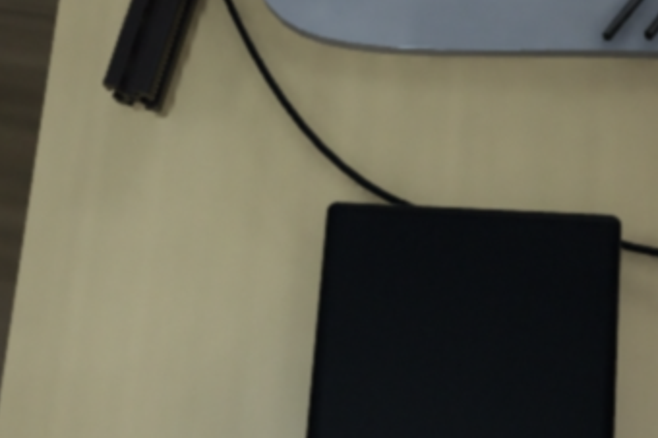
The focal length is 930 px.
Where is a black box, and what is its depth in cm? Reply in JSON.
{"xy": [420, 303], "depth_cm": 39.9}
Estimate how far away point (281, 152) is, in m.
0.479
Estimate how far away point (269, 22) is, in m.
0.494
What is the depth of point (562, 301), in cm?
38.9
